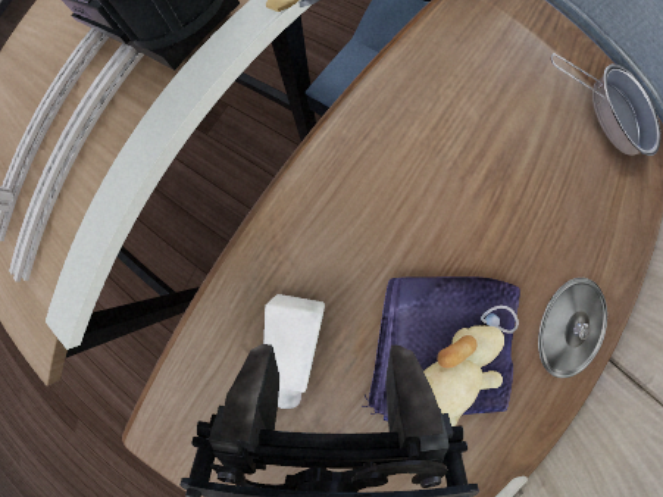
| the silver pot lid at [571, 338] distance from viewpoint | 20.0 cm |
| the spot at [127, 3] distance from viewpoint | 13.2 cm |
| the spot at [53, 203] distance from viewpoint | 22.1 cm |
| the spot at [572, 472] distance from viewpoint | 16.1 cm |
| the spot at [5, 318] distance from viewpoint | 22.3 cm |
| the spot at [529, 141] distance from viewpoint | 20.8 cm |
